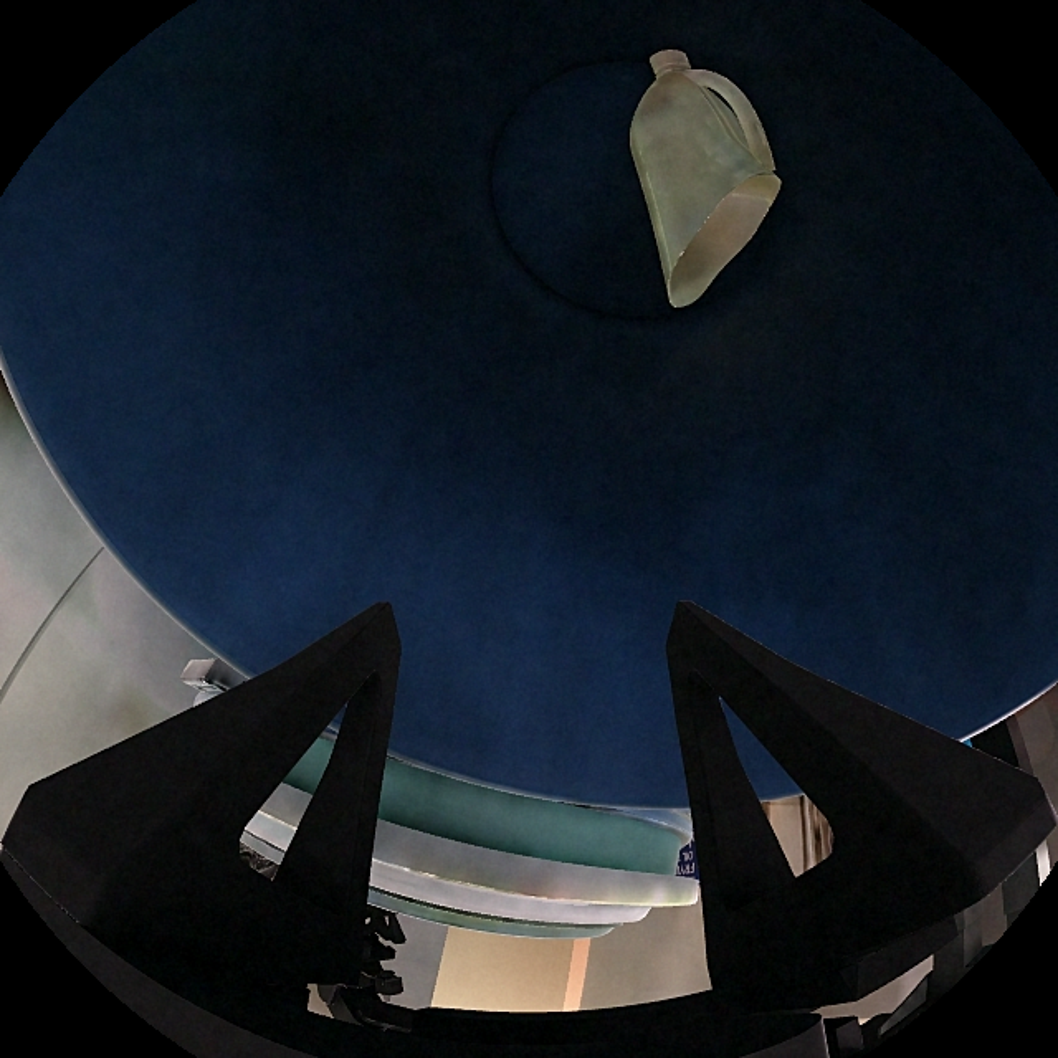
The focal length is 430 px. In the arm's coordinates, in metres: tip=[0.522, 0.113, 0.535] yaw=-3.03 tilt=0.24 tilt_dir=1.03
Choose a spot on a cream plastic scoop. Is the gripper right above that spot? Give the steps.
Cream plastic scoop: pixel (706, 187)
Where the gripper would land: (590, 278)
Offset right in the picture ~ 0.101 m
Offset up in the picture ~ 0.121 m
Picture right, in the arm's axes = (cos(yaw), sin(yaw)) = (cos(-3.03), sin(-3.03)) = (-0.994, -0.111)
Picture up, in the arm's axes = (-sin(yaw), cos(yaw)) = (0.111, -0.994)
Move = offset right * picture right + offset up * picture up = 0.101 * (-0.994, -0.111) + 0.121 * (0.111, -0.994) = (-0.087, -0.131) m
Target = tip + move = (0.522, 0.113) + (-0.087, -0.131) = (0.435, -0.018) m
Distance to move = sqrt((-0.087)**2 + (-0.131)**2) = 0.157 m
Lined up (within 0.02 m)? 0.157 >= 0.02, so no
